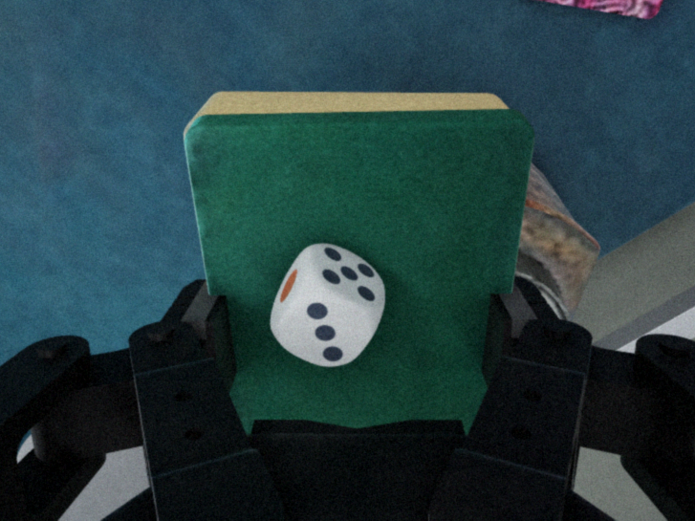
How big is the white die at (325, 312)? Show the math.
Real size ≈ 2.3 cm
Edge pixels: (302, 359), (355, 254)
Size in the image = √((355 − 302)² + (359 − 254)²) = 118 px
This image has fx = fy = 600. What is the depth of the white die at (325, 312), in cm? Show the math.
Distance = focal length × real size ÷ size in the image = 600 × 2.3 ÷ 118 = 11.7 cm
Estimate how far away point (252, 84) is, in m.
0.238
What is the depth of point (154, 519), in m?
0.071
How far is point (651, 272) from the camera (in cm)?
114.5
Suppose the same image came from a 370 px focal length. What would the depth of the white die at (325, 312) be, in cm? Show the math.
Distance = focal length × real size ÷ size in the image = 370 × 2.3 ÷ 118 = 7.2 cm
